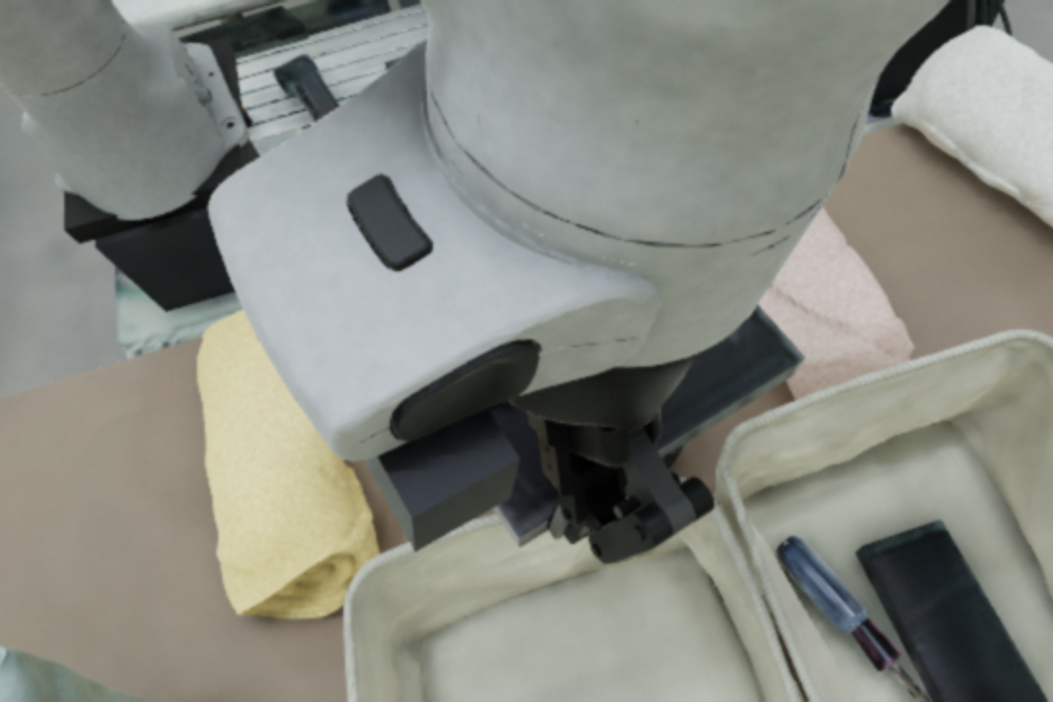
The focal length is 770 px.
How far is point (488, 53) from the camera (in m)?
0.123
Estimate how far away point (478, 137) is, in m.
0.134
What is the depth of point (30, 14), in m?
0.554
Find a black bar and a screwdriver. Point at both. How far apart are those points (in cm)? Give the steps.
Black bar: at (933, 638), depth: about 49.1 cm
Screwdriver: at (864, 632), depth: about 49.2 cm
Difference across the image: about 4.3 cm
Depth difference = 49.2 - 49.1 = 0.1 cm
Distance = sqrt(difference across the image^2 + depth difference^2) = sqrt(4.3^2 + 0.1^2) = 4.3 cm
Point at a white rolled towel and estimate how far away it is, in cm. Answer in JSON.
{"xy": [1013, 112], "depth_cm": 61.1}
